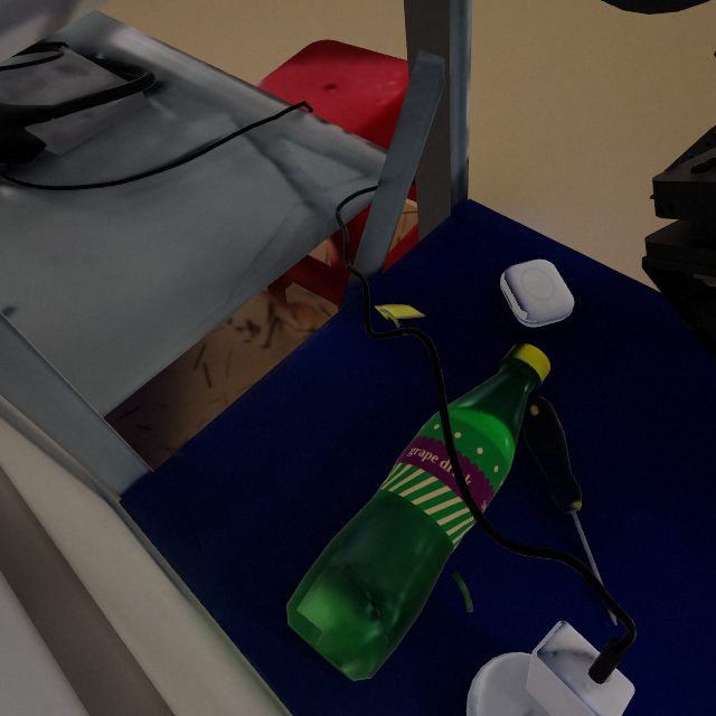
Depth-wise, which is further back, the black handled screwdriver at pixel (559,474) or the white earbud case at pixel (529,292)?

The white earbud case.

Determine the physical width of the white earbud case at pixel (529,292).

46 millimeters.

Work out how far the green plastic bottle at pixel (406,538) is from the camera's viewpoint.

331 millimeters.

